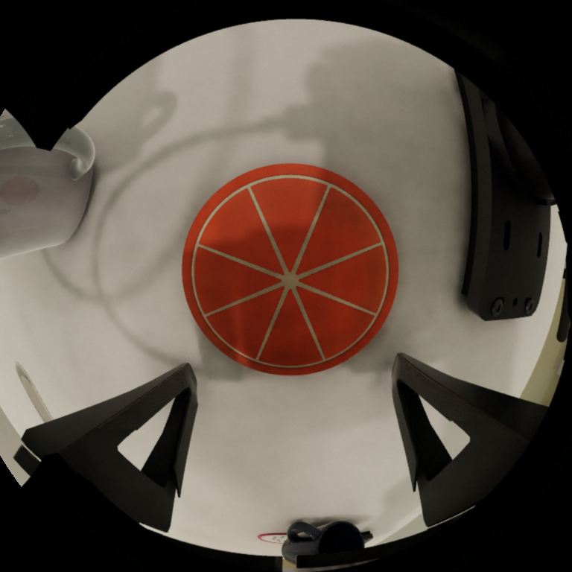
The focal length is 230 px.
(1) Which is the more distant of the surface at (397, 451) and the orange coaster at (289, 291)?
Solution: the surface at (397, 451)
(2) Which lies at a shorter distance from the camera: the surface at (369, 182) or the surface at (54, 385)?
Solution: the surface at (369, 182)
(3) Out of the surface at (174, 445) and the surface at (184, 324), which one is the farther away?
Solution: the surface at (184, 324)
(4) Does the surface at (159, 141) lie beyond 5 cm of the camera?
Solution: yes
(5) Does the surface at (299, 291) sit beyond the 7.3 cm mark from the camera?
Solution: yes
